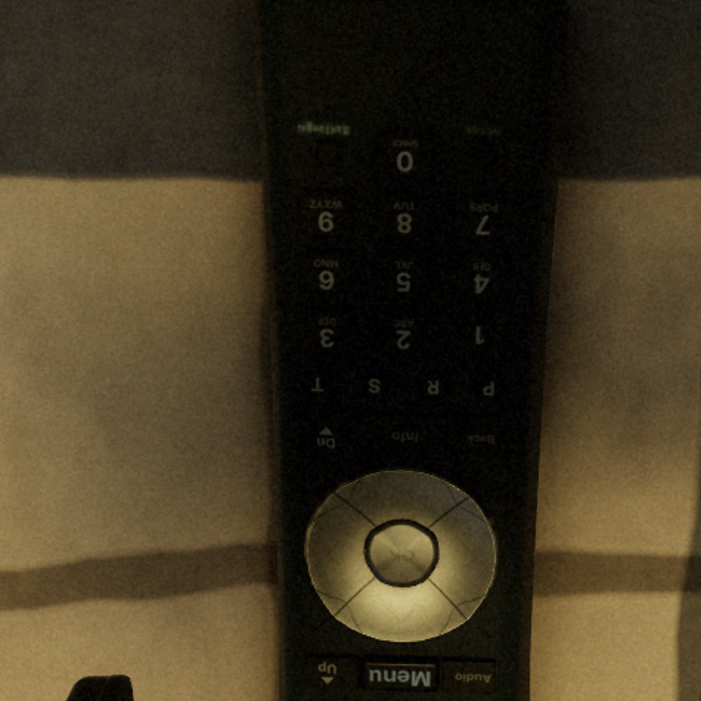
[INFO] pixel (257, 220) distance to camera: 0.212 metres
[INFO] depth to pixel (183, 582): 0.237 metres
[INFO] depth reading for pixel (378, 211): 0.192 metres
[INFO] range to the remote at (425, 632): 0.212 metres
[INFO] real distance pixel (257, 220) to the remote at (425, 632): 0.079 metres
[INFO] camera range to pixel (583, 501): 0.225 metres
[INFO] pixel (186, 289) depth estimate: 0.217 metres
